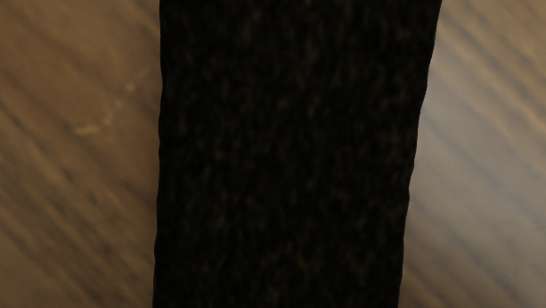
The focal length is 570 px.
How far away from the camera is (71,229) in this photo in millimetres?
116

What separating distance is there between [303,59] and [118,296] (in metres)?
0.083

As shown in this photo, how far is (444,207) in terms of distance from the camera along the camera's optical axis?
0.117m

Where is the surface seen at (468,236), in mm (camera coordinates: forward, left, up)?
(117, -40, -17)

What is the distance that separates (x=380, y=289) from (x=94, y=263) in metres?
0.077

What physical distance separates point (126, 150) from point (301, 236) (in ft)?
0.230

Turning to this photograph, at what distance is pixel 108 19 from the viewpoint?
0.380 feet

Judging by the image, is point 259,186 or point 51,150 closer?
point 259,186

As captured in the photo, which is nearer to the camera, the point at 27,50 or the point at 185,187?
the point at 185,187

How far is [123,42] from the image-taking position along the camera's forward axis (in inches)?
4.57

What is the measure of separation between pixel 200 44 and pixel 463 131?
8.1 cm

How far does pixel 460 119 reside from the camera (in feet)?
0.383

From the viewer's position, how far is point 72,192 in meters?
0.116

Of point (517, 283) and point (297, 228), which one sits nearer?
point (297, 228)

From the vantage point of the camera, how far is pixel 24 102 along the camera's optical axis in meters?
0.116

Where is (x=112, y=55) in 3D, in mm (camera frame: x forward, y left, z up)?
(116, 32, 20)

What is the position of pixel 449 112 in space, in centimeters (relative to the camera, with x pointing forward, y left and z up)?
(11.7, -3.6, 0.9)

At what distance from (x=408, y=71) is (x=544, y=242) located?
0.083 metres

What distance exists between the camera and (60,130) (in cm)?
11.6

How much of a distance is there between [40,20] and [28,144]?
2.5 cm

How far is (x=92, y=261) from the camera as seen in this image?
0.382ft
